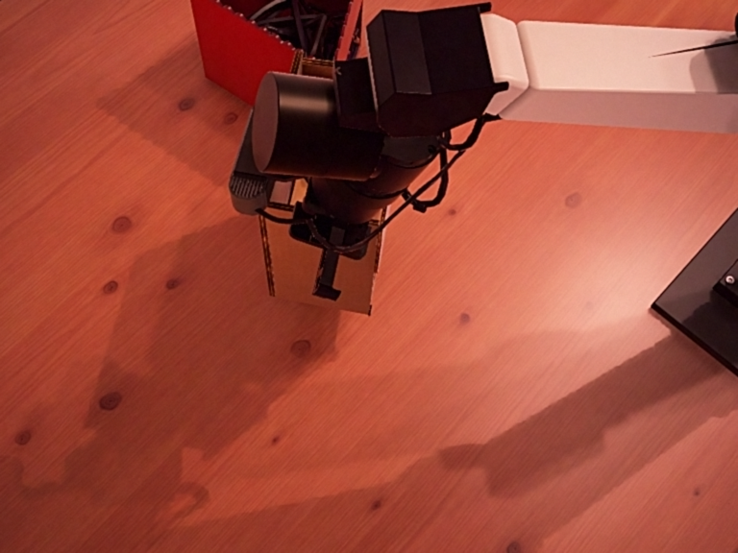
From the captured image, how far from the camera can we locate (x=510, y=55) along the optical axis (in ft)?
1.796

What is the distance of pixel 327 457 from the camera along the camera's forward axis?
2.915 ft

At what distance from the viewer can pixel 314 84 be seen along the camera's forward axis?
1.884ft

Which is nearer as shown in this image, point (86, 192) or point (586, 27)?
point (586, 27)

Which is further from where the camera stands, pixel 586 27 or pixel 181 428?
pixel 181 428

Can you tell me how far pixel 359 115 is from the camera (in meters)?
0.559

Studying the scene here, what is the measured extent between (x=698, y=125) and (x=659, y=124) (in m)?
0.028

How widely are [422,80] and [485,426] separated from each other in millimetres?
461

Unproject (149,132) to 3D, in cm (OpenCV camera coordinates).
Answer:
(-24.1, -15.9, 103.1)

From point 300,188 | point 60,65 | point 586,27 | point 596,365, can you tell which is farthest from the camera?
point 60,65

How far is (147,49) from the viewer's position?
1077mm

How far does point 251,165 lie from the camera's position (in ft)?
2.047

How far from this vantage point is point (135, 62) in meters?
1.068

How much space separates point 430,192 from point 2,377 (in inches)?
18.67

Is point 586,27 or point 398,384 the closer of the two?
point 586,27

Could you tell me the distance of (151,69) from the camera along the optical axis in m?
1.065

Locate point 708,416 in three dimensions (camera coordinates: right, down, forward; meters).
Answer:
(0.333, 0.137, 0.920)

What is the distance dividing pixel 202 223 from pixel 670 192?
0.507 metres

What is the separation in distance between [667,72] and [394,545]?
494mm

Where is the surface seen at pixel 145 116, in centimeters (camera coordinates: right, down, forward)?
(-24.7, -17.7, 103.9)

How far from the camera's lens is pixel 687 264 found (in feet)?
3.201

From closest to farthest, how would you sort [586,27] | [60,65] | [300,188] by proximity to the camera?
[586,27]
[300,188]
[60,65]

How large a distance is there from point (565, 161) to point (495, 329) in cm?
21.9
